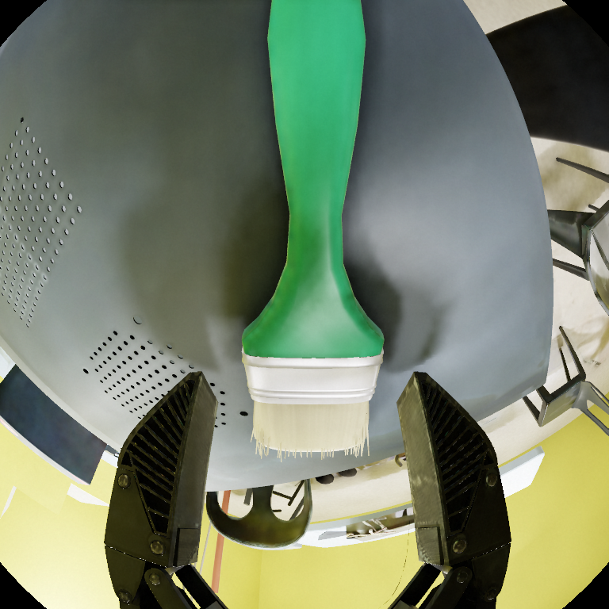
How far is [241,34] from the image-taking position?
49 mm

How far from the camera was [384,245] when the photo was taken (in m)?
0.086

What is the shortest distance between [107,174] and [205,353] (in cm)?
8.2

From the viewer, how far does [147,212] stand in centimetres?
7.9

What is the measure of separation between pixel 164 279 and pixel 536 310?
0.538ft

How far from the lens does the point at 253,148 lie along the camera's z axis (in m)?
0.069

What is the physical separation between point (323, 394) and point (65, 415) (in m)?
0.678

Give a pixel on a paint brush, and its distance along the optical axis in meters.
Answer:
(313, 70), 0.048 meters

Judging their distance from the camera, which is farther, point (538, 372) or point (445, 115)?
point (538, 372)

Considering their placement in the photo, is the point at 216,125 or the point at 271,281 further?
the point at 271,281

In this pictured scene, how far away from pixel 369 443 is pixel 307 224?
0.471 ft

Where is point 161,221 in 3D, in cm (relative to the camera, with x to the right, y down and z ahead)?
(-4.8, -2.8, 8.1)

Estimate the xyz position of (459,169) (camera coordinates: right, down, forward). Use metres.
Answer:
(0.049, -0.043, 0.070)

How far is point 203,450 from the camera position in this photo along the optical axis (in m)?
0.088

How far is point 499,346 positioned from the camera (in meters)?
0.111

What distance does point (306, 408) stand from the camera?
4.39 inches

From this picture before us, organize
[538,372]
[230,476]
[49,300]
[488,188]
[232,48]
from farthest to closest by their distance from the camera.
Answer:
[230,476] > [538,372] > [49,300] > [488,188] > [232,48]

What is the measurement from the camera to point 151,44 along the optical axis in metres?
0.047
